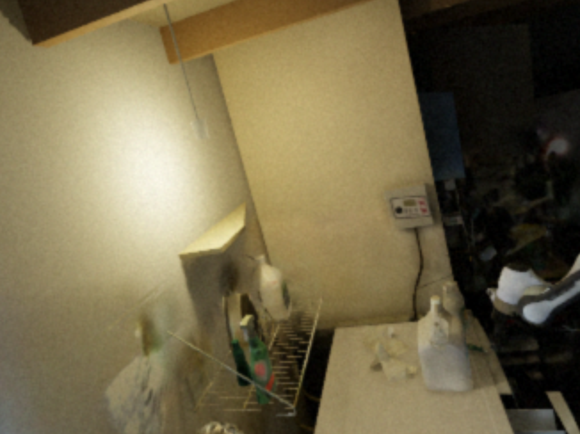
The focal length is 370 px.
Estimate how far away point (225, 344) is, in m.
1.437
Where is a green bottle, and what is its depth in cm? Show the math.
Location: (260, 356)
Opposite edges: (249, 314), (269, 401)
Apparent span = √((269 - 249)² + (401 - 314)²) = 89 px
Real span ≈ 26.8 cm
Depth = focal length · real span / apparent span = 370 · 26.8 / 89 = 111.4 cm
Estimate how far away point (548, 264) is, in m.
2.104
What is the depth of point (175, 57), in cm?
145.0
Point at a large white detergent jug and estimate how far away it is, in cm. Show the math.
Location: (445, 361)
Opposite edges: (418, 352), (465, 345)
Apparent span = √((465 - 418)² + (352 - 345)²) = 48 px
Real span ≈ 16.6 cm
Depth = focal length · real span / apparent span = 370 · 16.6 / 48 = 128.0 cm
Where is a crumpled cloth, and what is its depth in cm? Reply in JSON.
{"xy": [395, 367], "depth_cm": 146.3}
